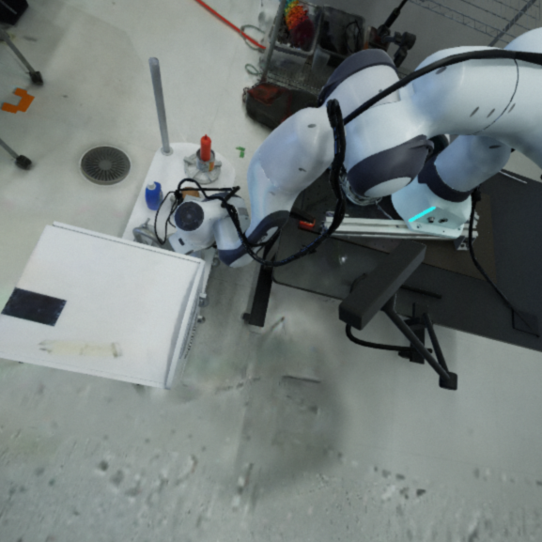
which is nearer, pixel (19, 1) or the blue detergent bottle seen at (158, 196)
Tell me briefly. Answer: The blue detergent bottle seen at (158, 196), I think.
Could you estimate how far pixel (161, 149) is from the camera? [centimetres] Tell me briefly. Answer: Pixel (161, 149) sits about 109.5 cm away.
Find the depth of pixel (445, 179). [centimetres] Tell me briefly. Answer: About 68.2 cm.
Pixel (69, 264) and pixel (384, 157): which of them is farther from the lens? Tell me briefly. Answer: The farther one is pixel (69, 264).
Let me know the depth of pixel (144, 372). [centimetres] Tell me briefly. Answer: Roughly 53.1 cm.
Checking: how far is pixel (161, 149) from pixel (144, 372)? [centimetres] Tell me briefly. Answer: It's about 86.2 cm.
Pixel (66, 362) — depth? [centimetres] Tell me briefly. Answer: Close to 50.6 cm.
